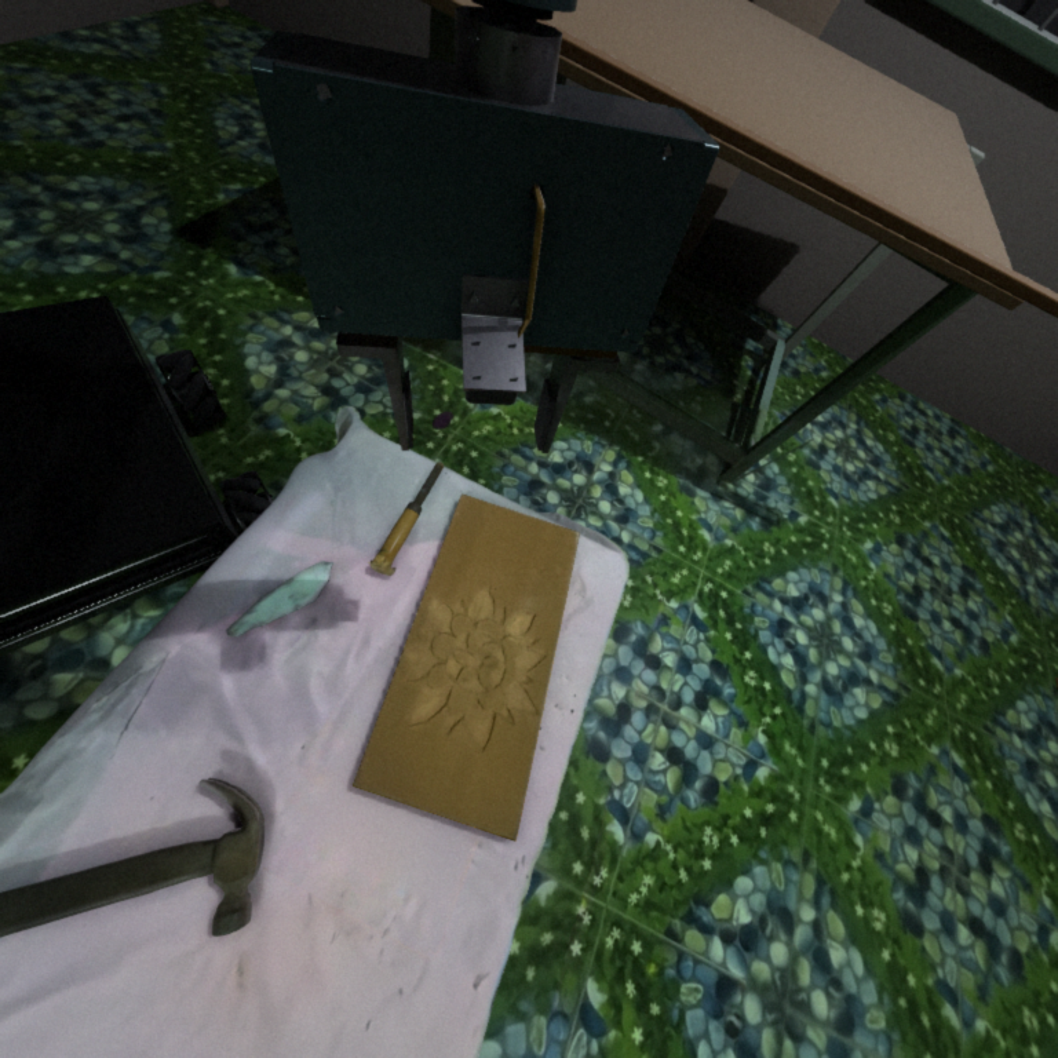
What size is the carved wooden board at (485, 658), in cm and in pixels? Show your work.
Real span: about 35.9 cm
Opposite edges: (433, 814), (533, 516)
Apparent span = sqrt((533 - 433)^2 + (814 - 516)^2) = 314 px
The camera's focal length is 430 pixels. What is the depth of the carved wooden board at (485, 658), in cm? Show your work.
Depth = focal length * real span / apparent span = 430 * 35.9 / 314 = 49.2 cm
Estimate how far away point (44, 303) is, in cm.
108.2
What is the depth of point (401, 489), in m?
0.59
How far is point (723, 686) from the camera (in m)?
1.09
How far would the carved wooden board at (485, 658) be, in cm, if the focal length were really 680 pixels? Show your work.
Depth = focal length * real span / apparent span = 680 * 35.9 / 314 = 77.7 cm
